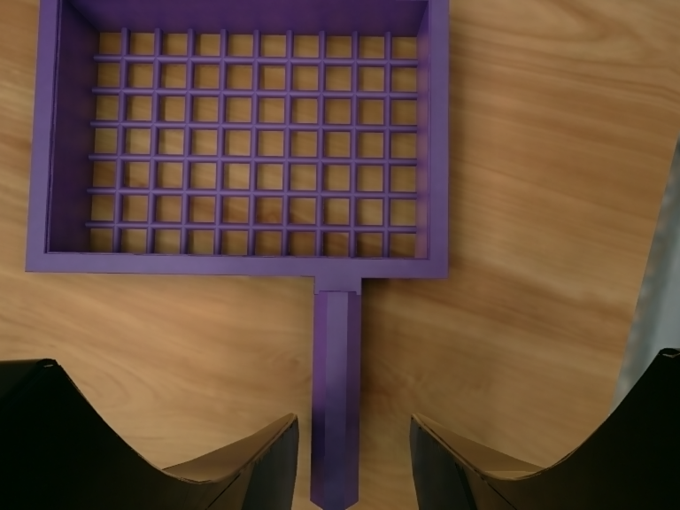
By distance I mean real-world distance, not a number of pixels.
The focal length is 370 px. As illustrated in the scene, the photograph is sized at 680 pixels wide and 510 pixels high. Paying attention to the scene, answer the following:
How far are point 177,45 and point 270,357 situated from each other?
131mm

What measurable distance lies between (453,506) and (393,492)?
0.241ft

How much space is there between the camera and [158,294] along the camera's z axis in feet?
0.479

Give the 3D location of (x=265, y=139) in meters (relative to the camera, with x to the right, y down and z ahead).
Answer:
(-0.030, -0.046, 0.149)

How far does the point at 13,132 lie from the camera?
0.489ft

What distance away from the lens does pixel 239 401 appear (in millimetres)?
144

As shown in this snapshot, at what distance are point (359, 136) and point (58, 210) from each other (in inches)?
4.42

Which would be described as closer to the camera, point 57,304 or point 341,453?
point 341,453

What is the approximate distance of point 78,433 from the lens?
0.028 metres

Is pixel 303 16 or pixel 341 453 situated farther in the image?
pixel 303 16

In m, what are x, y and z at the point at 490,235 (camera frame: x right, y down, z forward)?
(0.060, -0.008, 0.147)

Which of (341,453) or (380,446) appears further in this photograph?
(380,446)

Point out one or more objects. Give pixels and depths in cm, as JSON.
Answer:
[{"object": "sieve", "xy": [60, 51], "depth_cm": 12.9}]

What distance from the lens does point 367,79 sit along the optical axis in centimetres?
15.0

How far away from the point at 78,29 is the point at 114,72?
0.055ft

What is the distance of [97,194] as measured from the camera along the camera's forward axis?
0.145 m

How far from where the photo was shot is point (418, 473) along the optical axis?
0.368ft

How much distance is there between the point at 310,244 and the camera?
0.147 m
